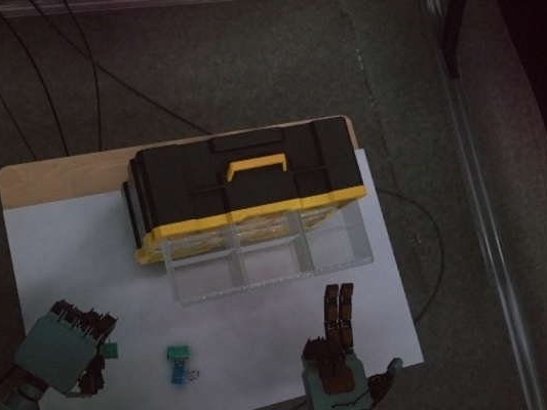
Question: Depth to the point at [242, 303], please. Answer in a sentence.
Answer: Measured from the camera, the point at [242, 303] is 153 centimeters away.

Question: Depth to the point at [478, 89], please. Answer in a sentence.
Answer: Measured from the camera, the point at [478, 89] is 259 centimeters away.

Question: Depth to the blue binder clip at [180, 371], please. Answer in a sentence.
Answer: Measured from the camera, the blue binder clip at [180, 371] is 144 centimeters away.

